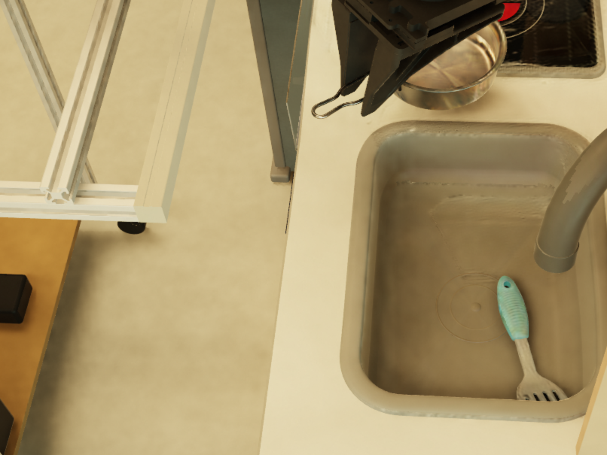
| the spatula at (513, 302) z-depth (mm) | 787 |
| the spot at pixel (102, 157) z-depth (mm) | 1711 |
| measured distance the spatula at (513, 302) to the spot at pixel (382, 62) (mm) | 213 |
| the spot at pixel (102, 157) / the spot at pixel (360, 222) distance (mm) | 1018 |
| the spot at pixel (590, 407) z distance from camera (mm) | 604 |
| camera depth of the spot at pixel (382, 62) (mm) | 705 |
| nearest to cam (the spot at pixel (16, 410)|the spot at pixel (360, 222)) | spot at pixel (360, 222) |
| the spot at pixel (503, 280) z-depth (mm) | 799 |
